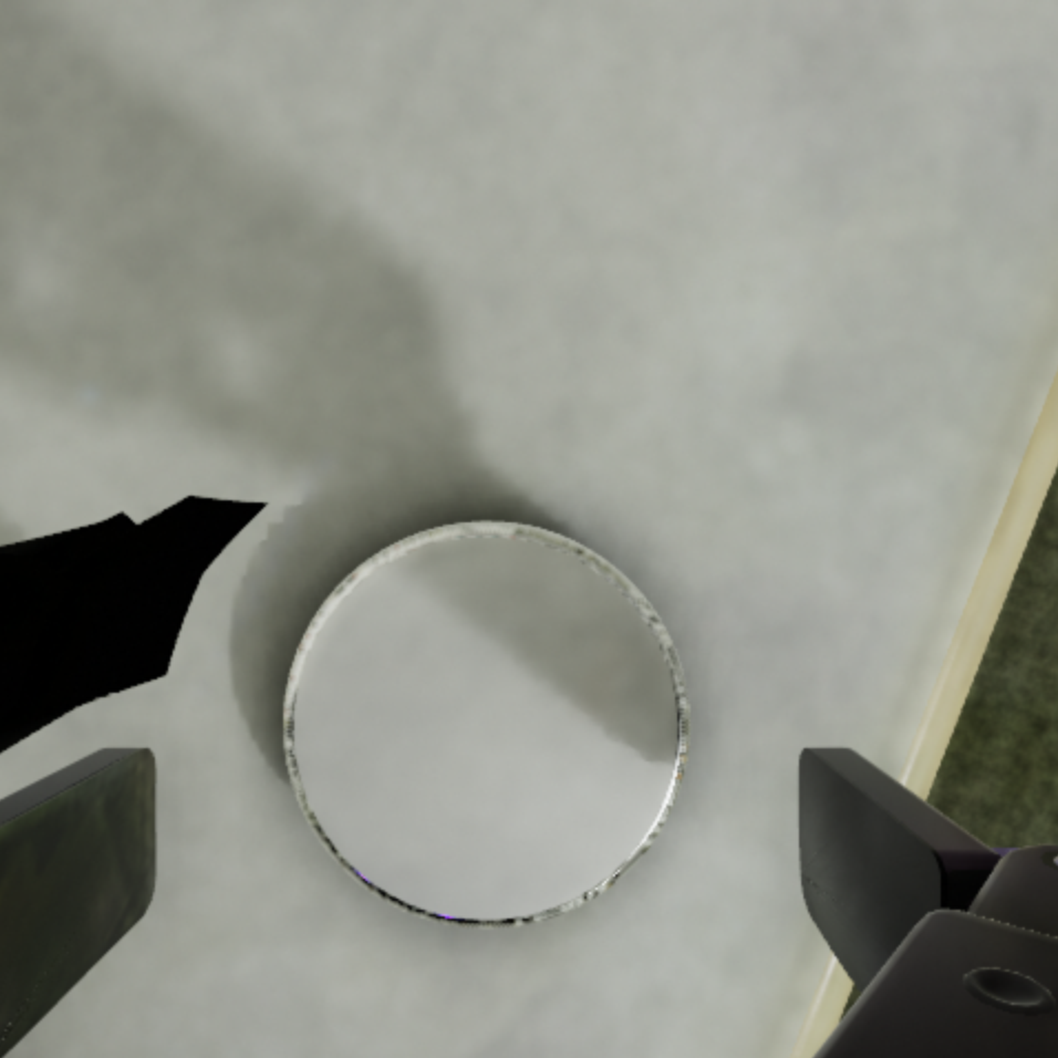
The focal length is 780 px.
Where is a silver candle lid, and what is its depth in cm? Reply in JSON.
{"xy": [463, 711], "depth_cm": 12.0}
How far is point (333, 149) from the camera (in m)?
0.132
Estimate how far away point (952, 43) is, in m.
0.132
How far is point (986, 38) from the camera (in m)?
0.132
